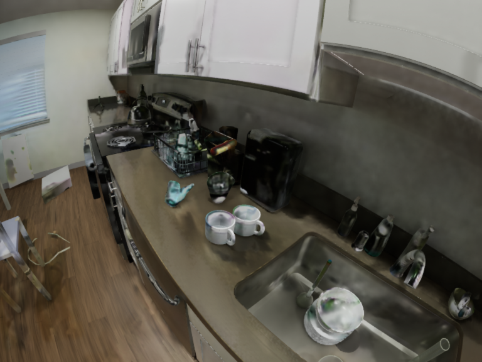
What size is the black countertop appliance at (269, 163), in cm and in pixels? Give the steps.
Actual size ~ 27.4 cm
Opposite edges: (259, 204), (277, 132)
Apparent size = sqrt((277 - 259)**2 + (204 - 132)**2) = 74 px
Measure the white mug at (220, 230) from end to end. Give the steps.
Actual size ~ 10.8 cm
Opposite edges: (220, 209), (220, 244)
Apparent size = 244 - 209 = 35 px
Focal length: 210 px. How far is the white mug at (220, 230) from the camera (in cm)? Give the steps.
Depth = focal length * actual size / apparent size = 210 * 10.8 / 35 = 64.8 cm
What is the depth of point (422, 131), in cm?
47.3
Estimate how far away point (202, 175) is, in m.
0.971
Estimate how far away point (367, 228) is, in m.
0.679
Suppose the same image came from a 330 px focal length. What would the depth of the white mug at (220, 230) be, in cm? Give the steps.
Depth = focal length * actual size / apparent size = 330 * 10.8 / 35 = 101.8 cm
